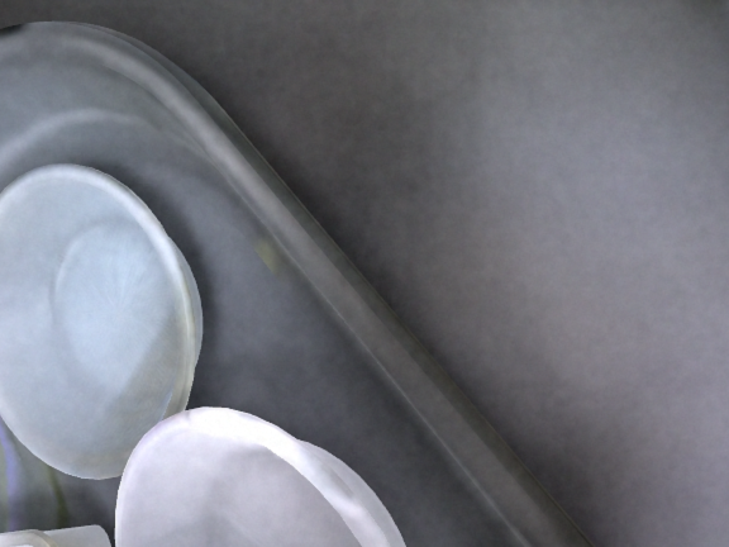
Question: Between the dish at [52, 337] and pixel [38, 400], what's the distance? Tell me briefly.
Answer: roughly 17 millimeters

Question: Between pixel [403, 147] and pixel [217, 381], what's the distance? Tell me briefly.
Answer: roughly 74 millimeters

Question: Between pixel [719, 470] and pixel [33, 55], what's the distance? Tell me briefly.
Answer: roughly 156 millimeters

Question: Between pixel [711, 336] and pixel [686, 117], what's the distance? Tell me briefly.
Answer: roughly 39 millimeters

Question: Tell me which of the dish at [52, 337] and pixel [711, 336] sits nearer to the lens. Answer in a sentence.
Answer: Pixel [711, 336] is closest.

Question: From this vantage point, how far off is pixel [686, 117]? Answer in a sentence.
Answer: The depth is 97 millimeters.

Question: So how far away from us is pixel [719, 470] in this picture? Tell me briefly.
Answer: Roughly 101 millimeters from the viewpoint.

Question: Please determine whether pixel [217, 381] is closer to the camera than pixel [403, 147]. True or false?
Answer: false

